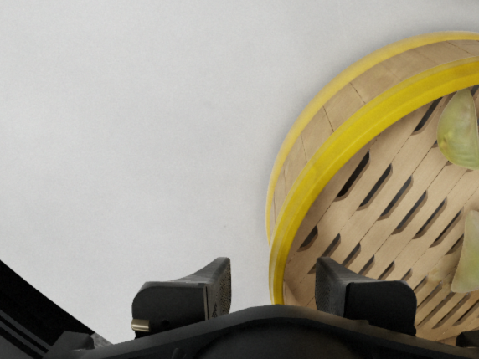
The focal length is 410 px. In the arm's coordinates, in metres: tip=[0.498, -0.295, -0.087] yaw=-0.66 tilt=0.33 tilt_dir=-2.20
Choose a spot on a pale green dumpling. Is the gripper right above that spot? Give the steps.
Pale green dumpling: at (478, 242)
Going straight down, the gripper lands at: (273, 272)
Error right in the picture: about 0.112 m
Error up in the picture: about 0.012 m
Picture right, in the arm's axes = (cos(yaw), sin(yaw)) = (cos(-0.66), sin(-0.66)) = (0.790, -0.613)
Picture up, in the arm's axes = (-sin(yaw), cos(yaw)) = (0.613, 0.790)
Move = error right * picture right + error up * picture up = 0.112 * (0.790, -0.613) + 0.012 * (0.613, 0.790) = (0.096, -0.059) m
Target = tip + move = (0.498, -0.295) + (0.096, -0.059) = (0.594, -0.354) m
Distance to move = sqrt(0.096^2 + (-0.059)^2) = 0.113 m
Lined up (within 0.02 m)? 0.113 >= 0.02, so no
